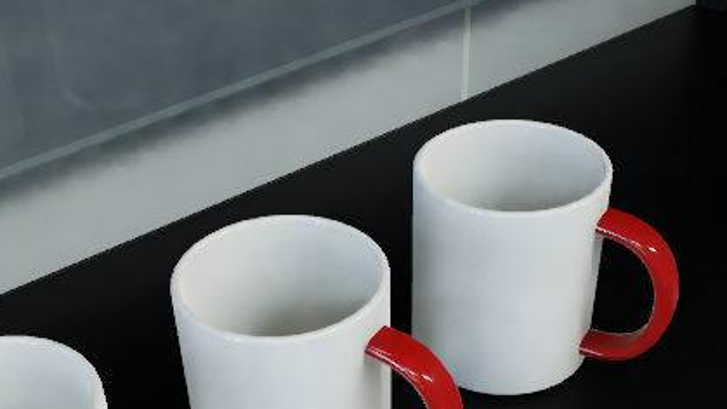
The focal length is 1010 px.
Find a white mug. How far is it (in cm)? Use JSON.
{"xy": [493, 231], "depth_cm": 39.9}
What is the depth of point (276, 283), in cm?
42.4
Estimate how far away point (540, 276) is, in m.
0.41
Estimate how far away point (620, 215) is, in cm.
41.0
